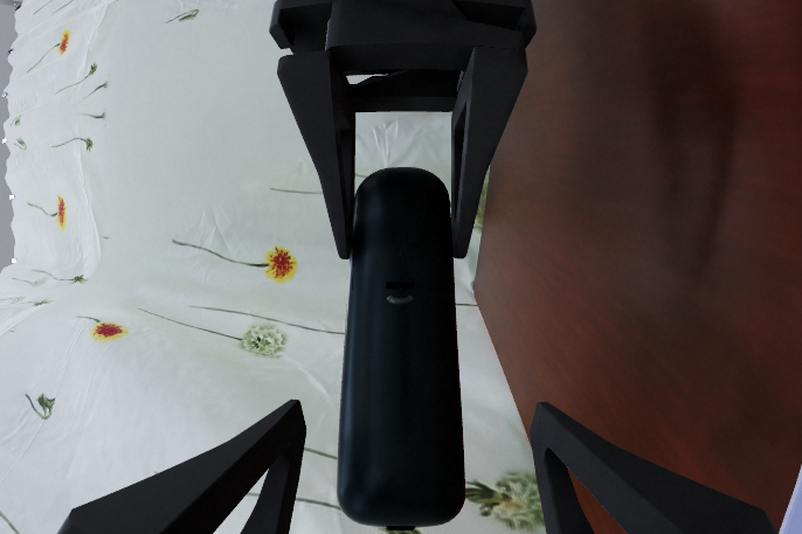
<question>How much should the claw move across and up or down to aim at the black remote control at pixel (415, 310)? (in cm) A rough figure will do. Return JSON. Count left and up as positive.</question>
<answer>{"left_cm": 0, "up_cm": 2}</answer>
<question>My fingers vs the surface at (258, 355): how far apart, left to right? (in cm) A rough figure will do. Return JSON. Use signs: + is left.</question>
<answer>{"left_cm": 21}</answer>
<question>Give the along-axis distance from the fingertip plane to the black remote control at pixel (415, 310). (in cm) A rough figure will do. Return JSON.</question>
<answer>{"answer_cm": 3}</answer>
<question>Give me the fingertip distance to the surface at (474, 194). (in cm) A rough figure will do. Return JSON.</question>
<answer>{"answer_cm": 8}</answer>
